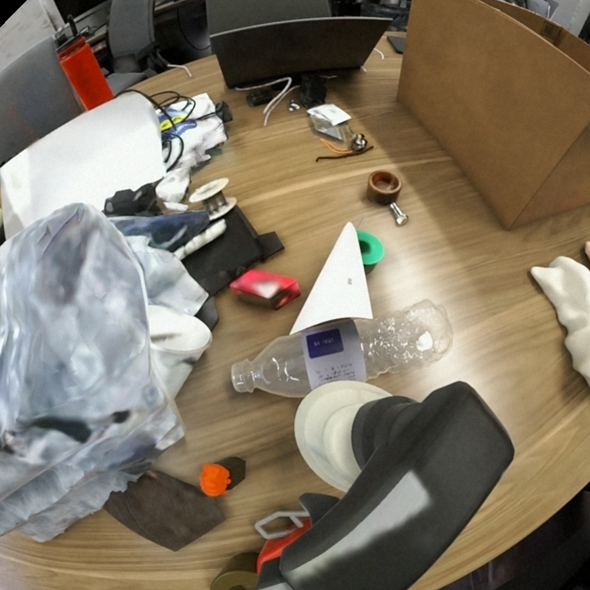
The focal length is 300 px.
From where this photo was taken, how far away is the crumpled pale blue bag seen at (23, 459)? Reply in plain English. About 0.109 m from the camera.
What's the z-distance of pixel (277, 284) from the camera? Reply in plain English. Around 0.312 m.
Which object has the greater depth, the red water bottle seen at (86, 89) or the clear plastic bottle seen at (325, 349)? Reply in plain English. The red water bottle.
